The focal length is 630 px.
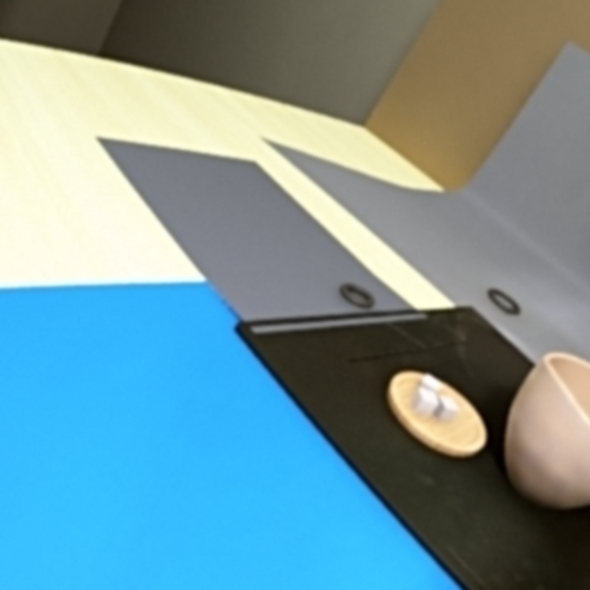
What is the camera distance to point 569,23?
0.723 metres

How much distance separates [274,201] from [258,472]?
298 millimetres

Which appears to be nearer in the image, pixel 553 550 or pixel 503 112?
pixel 553 550

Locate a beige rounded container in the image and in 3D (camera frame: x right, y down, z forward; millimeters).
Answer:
(548,446), at (119, 72, 272)

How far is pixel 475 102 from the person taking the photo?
825mm

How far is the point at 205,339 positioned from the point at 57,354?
7.9 cm

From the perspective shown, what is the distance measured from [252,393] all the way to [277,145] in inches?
16.32

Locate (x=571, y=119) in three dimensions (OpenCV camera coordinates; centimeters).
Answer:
(33.0, -22.4, 69.6)

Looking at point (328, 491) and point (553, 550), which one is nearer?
point (328, 491)

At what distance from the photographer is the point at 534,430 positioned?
0.915ft

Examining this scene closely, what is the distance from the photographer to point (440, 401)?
324 mm

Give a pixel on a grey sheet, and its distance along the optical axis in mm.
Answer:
(255, 211), 468 mm

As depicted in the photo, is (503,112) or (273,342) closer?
(273,342)

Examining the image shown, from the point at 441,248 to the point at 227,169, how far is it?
0.766ft

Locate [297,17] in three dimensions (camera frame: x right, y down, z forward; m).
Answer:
(-0.017, -0.701, 1.484)

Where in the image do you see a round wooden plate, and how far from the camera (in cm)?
[435,433], 31.2 cm

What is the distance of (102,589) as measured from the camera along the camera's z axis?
171 millimetres

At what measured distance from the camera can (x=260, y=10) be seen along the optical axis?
1.581 meters

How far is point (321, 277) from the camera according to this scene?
424 mm

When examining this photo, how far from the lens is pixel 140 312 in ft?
0.981
